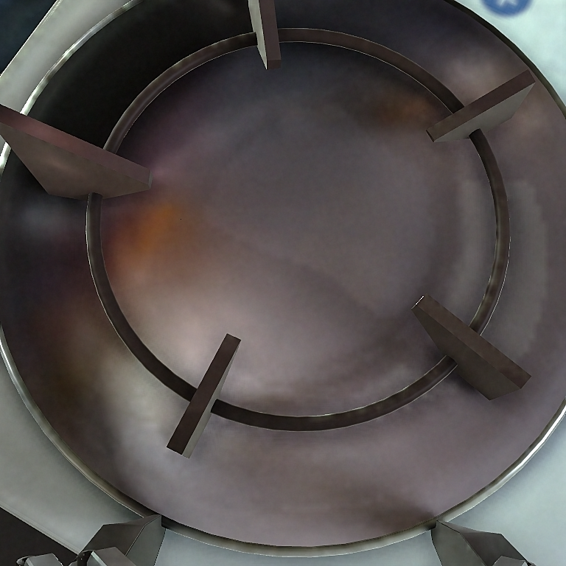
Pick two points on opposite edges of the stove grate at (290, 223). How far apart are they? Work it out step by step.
True span ~ 14.7 cm
Edge pixels: (253, 32), (330, 429)
Span in pixels = sqrt((330 - 253)**2 + (429 - 32)**2) = 404 px
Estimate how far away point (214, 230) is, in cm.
23.9
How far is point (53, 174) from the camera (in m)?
0.210
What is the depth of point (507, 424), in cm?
21.6
